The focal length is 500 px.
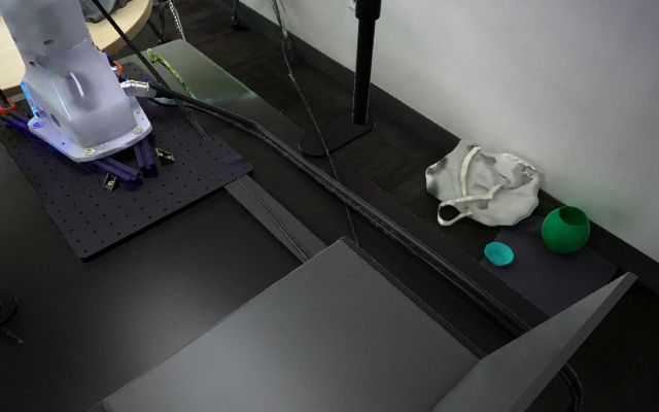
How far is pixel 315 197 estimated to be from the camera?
0.819 meters

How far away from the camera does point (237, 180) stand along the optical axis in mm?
831

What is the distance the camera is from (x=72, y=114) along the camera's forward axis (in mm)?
787

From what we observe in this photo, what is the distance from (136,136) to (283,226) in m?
0.307

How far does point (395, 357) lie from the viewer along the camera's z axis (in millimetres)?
512

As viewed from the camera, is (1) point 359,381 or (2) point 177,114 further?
(2) point 177,114

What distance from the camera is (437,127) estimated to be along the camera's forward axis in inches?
82.24

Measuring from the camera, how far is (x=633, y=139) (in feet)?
4.843

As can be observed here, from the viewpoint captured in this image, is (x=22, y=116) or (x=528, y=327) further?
(x=22, y=116)

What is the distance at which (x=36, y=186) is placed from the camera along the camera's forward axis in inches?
31.82

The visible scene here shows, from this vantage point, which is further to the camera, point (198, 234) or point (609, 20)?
point (609, 20)

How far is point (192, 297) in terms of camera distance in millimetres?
682

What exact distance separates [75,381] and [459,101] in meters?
1.678

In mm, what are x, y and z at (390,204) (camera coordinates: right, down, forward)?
(100, -3, 811)

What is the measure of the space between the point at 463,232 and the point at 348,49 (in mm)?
1036

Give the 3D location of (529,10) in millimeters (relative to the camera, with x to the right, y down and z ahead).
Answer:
(619, -603, 1542)

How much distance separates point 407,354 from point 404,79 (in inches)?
69.29
